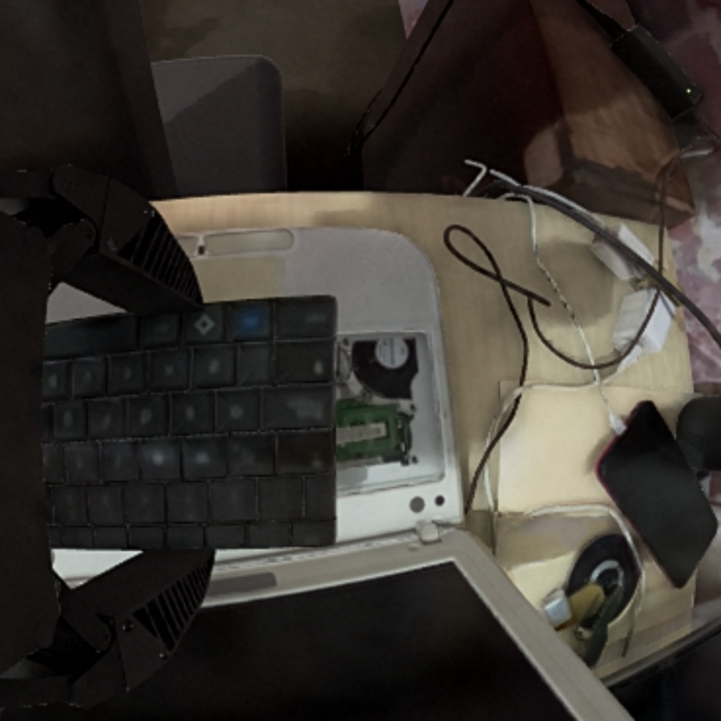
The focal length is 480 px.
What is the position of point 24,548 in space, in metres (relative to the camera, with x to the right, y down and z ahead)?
(-0.059, 0.029, 0.064)

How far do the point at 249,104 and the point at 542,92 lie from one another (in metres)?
0.448

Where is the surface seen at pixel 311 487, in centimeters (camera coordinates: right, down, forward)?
(-1.7, 4.4, 16.1)

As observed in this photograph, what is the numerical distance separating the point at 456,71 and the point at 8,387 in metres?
0.585

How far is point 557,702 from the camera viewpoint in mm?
138

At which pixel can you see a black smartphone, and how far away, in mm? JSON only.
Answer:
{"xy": [659, 491], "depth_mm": 324}

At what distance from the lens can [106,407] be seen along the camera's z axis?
0.163 meters

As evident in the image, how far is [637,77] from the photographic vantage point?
0.360 metres

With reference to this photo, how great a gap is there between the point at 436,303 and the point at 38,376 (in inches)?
9.42

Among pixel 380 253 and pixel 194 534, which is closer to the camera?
pixel 194 534

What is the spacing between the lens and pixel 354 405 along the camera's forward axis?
27.8 cm

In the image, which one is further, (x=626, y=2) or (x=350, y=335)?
(x=626, y=2)

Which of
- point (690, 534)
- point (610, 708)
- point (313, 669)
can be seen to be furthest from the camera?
point (690, 534)

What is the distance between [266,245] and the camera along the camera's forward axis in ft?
0.875

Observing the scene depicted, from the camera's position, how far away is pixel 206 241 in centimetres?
25.9

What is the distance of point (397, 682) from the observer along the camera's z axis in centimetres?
15.7

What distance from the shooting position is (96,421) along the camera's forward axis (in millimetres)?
162

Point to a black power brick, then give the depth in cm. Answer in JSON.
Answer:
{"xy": [671, 98], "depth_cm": 35.0}

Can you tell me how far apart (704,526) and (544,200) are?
31.7 centimetres
